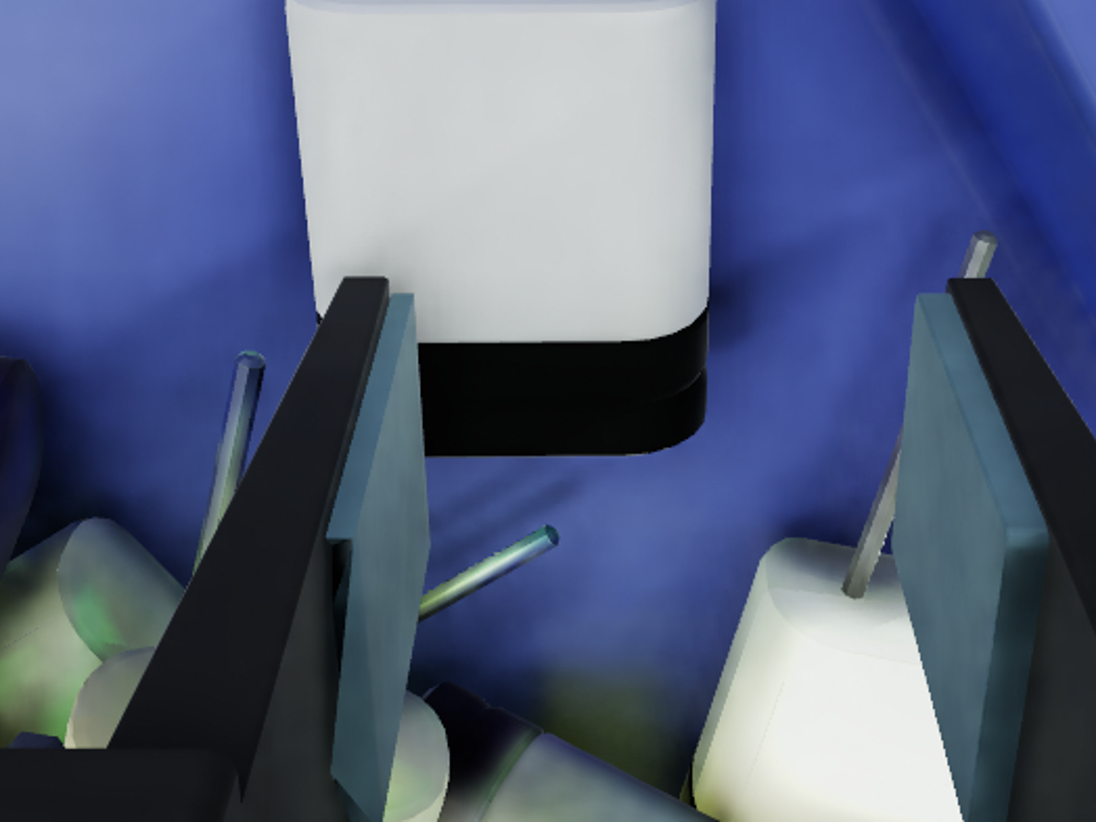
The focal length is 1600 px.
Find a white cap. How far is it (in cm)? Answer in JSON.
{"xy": [584, 70], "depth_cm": 14.1}
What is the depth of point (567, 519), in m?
0.186
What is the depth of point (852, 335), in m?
0.175
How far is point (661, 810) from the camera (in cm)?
18.2
